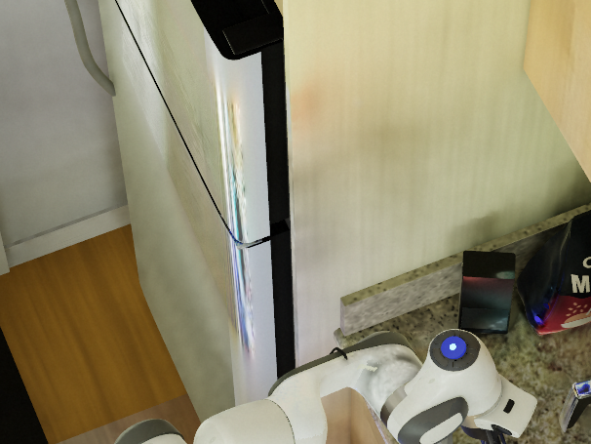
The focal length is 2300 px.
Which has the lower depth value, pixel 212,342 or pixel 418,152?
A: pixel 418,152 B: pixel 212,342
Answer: A
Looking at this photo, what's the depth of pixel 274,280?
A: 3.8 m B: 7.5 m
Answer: A
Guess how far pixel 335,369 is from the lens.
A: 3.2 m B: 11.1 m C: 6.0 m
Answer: A
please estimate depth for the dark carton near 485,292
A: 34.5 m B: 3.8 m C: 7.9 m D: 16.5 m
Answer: B
